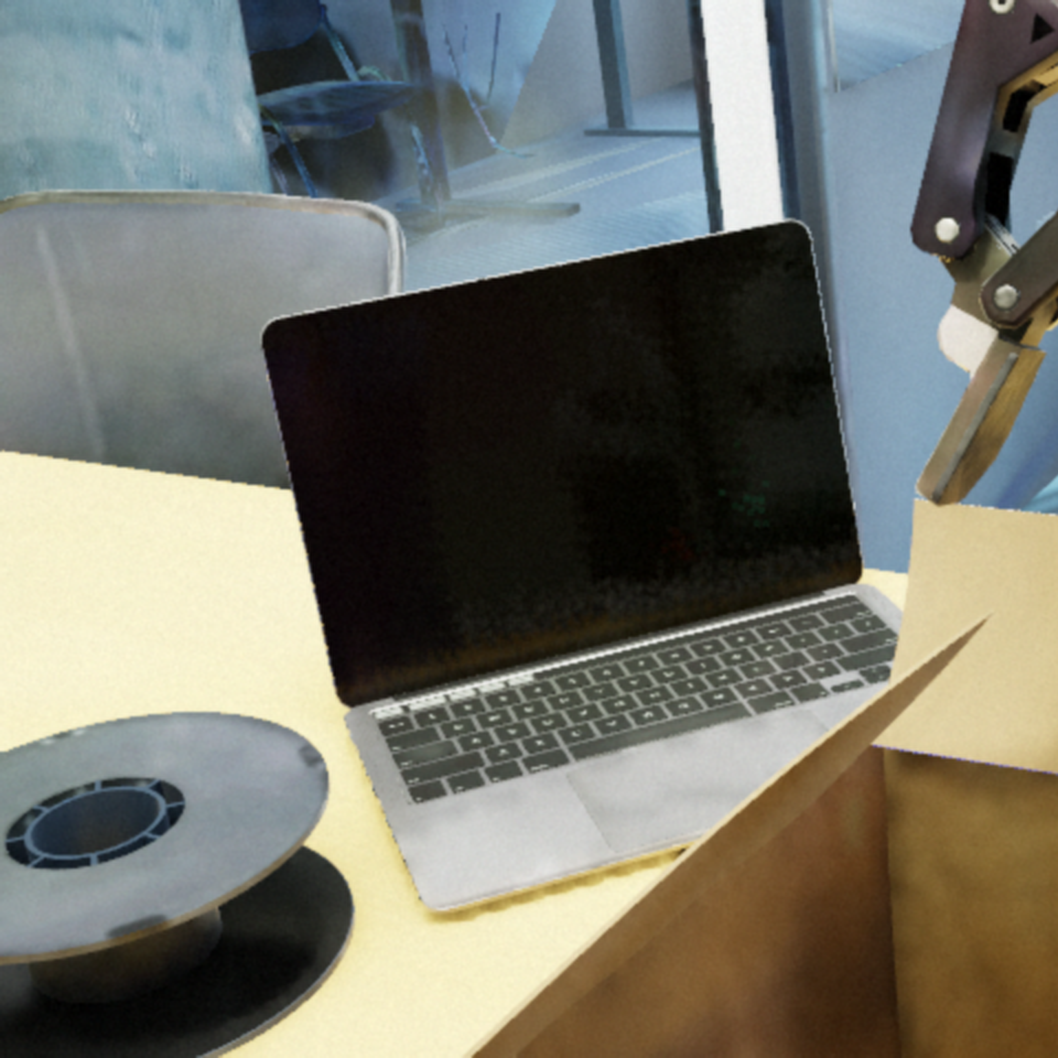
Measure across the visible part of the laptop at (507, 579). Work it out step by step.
Physical size ≈ 30.3 cm
Edges: (320, 625), (852, 495)
Apparent size = √((852 − 320)² + (625 − 495)²) = 548 px
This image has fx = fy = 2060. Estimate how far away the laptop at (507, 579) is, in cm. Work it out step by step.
Distance = focal length × physical size / apparent size = 2060 × 30.3 / 548 = 113.9 cm
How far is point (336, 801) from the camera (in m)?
1.016
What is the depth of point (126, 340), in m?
1.629
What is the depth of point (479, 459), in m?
1.090
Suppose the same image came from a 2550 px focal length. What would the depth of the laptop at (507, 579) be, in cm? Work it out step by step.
Distance = focal length × physical size / apparent size = 2550 × 30.3 / 548 = 141.0 cm
